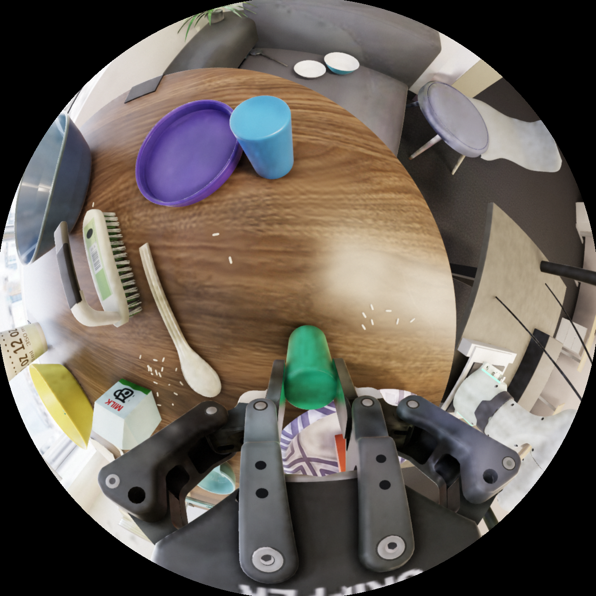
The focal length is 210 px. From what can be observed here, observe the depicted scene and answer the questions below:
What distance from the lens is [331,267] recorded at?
0.146 meters

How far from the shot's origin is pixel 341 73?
0.578 meters

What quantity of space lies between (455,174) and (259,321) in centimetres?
176.3

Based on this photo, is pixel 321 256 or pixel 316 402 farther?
pixel 321 256

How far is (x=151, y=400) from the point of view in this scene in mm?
172

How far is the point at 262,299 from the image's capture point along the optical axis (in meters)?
0.151

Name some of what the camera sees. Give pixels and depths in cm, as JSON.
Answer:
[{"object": "chair", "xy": [437, 110], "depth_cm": 56.1}, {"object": "yellow bowl", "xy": [90, 408], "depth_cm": 18.6}, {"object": "white spoon", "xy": [192, 375], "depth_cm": 15.6}, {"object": "dark blue bowl", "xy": [77, 216], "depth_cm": 11.9}, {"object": "purple lid", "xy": [202, 132], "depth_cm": 11.6}, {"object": "blue cylinder", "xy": [267, 141], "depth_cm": 7.6}]

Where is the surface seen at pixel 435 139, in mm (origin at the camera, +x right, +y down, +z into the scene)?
(798, -922, 768)

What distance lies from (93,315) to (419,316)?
0.254m

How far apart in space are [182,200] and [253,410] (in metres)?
0.137

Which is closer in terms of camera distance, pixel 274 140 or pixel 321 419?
pixel 274 140

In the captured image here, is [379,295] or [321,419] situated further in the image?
[321,419]

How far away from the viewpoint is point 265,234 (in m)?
0.140

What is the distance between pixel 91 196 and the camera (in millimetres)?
125

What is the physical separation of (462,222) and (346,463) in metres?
1.713

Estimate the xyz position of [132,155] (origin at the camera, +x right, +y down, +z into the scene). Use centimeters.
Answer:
(-15.7, -13.5, 11.9)

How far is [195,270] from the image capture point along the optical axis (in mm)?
146

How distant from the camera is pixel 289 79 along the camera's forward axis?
2.005 feet
